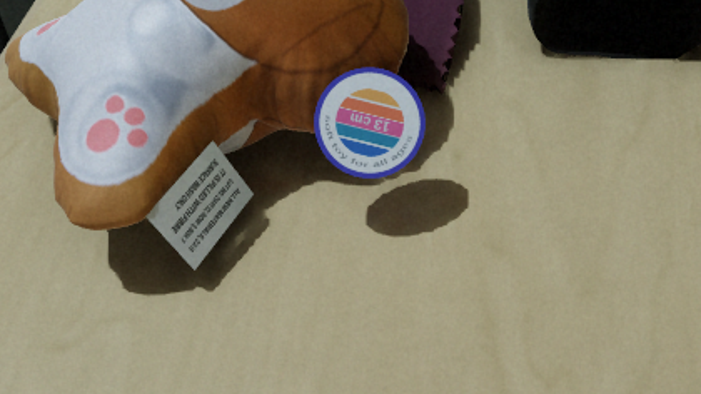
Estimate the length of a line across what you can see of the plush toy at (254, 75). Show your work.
Physical span ≈ 12.0 cm
Opposite edges: (53, 173), (403, 3)
Span in the image = √((403 − 53)² + (173 − 3)²) = 389 px
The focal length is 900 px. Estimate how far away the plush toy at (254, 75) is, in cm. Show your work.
Distance from the camera = focal length × physical span ÷ span in the image = 900 × 12.0 ÷ 389 = 27.8 cm
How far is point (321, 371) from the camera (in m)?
0.248
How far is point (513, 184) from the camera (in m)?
0.292
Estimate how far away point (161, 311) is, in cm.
26.6
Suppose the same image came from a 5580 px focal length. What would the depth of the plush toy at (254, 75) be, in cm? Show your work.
Distance from the camera = focal length × physical span ÷ span in the image = 5580 × 12.0 ÷ 389 = 172.1 cm
